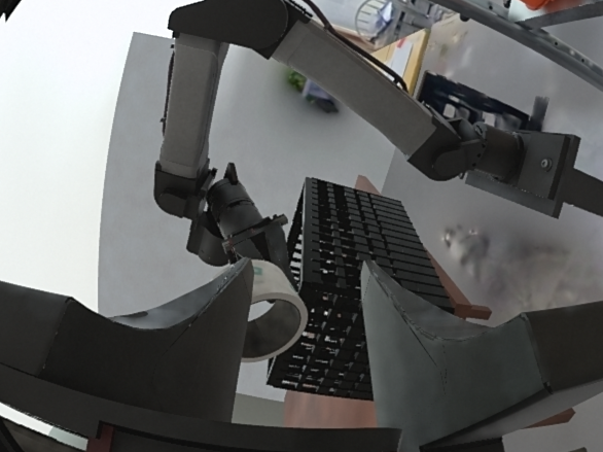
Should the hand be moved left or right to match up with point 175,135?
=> Left.
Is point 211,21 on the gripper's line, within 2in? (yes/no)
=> No.
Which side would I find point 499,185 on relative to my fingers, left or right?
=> Right.
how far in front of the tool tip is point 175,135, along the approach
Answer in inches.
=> 10.1in.
